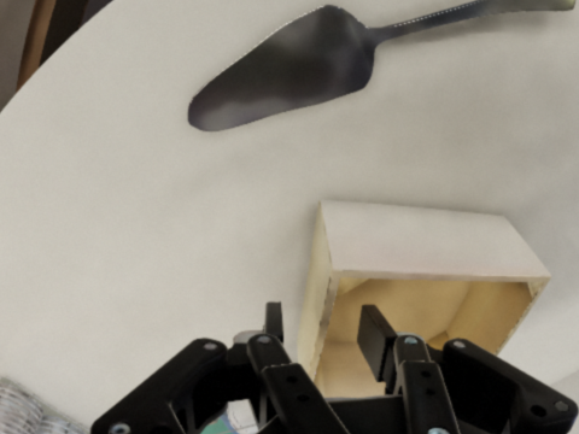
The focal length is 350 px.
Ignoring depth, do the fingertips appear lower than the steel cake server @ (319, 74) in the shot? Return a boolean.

True.

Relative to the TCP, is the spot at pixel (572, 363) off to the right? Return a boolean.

True

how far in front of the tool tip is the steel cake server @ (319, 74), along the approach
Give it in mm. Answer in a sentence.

The forward distance from the fingertips along the tool axis to the steel cake server @ (319, 74) is 15 millimetres.

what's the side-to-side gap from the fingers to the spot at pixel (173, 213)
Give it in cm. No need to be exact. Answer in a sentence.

The left/right displacement of the spot at pixel (173, 213) relative to the tool tip is 8 centimetres to the left.

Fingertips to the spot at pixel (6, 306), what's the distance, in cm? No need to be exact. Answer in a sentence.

The spot at pixel (6, 306) sits 31 centimetres from the gripper's fingertips.

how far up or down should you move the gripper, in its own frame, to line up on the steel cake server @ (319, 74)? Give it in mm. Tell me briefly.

Move 119 millimetres up.

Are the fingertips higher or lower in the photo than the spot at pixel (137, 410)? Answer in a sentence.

In the photo, the fingertips appear higher than the spot at pixel (137, 410).

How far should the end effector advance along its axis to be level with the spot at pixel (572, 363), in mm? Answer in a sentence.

The spot at pixel (572, 363) lies ahead of the gripper tips, along the gripper axis, by 131 millimetres.

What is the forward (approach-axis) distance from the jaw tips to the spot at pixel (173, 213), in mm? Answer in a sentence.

Ignoring sideways offset, the spot at pixel (173, 213) is ahead of the fingertips along the gripper's pointing direction by 53 millimetres.

